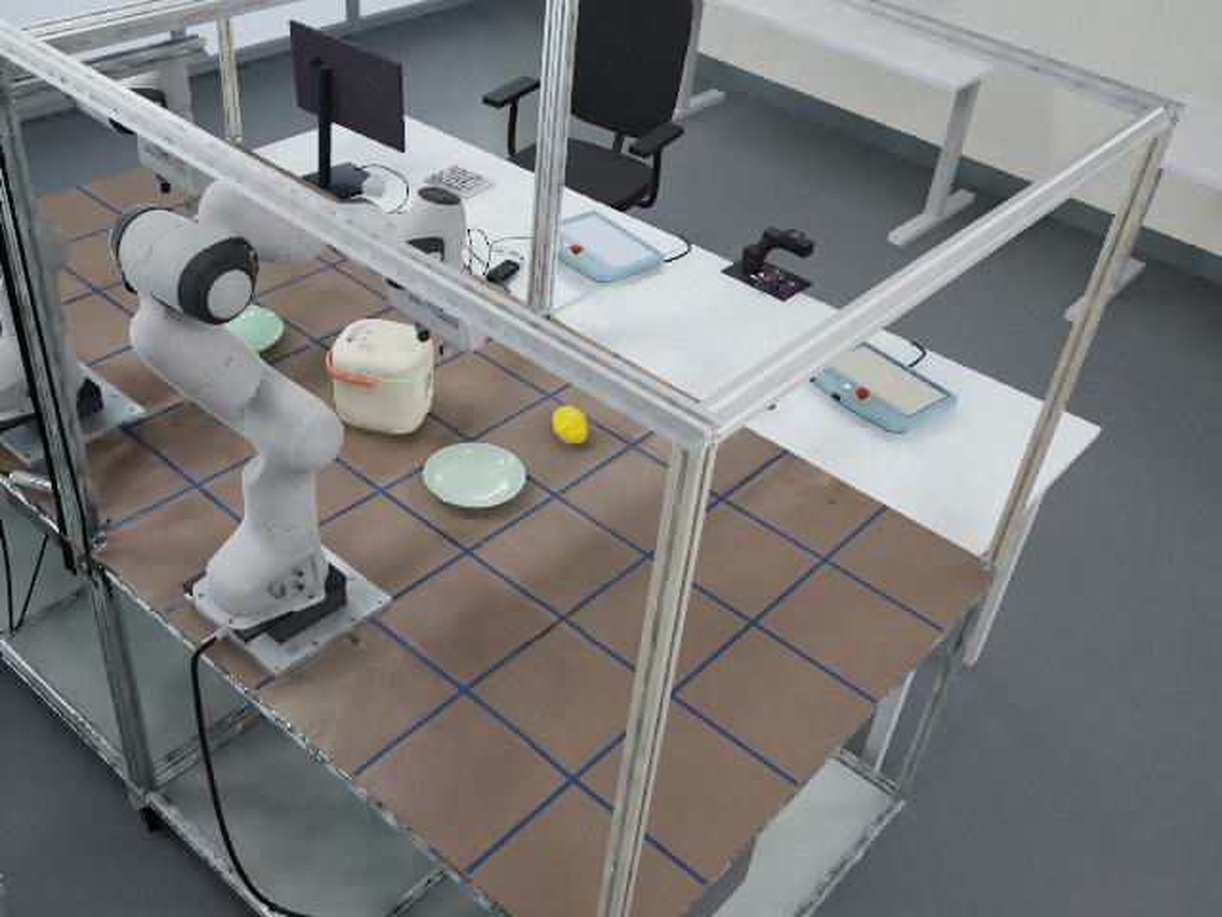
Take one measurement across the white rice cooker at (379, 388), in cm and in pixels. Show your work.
Actual size ≈ 22.7 cm
Edge pixels: (379, 319), (379, 431)
Apparent size = 431 − 319 = 112 px
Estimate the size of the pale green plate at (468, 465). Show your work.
Actual size ≈ 19.8 cm
Edge pixels: (423, 475), (525, 475)
Apparent size = 525 − 423 = 102 px
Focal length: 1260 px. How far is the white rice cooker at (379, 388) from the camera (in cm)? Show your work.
Distance = focal length × actual size / apparent size = 1260 × 22.7 / 112 = 255.4 cm
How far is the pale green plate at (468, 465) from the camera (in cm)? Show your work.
Distance = focal length × actual size / apparent size = 1260 × 19.8 / 102 = 244.6 cm
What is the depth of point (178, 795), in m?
2.69
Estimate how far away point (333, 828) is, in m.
2.66
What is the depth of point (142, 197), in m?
3.26
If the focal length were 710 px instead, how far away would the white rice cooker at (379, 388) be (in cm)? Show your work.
Distance = focal length × actual size / apparent size = 710 × 22.7 / 112 = 143.9 cm
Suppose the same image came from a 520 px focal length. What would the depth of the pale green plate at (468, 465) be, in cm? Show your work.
Distance = focal length × actual size / apparent size = 520 × 19.8 / 102 = 100.9 cm
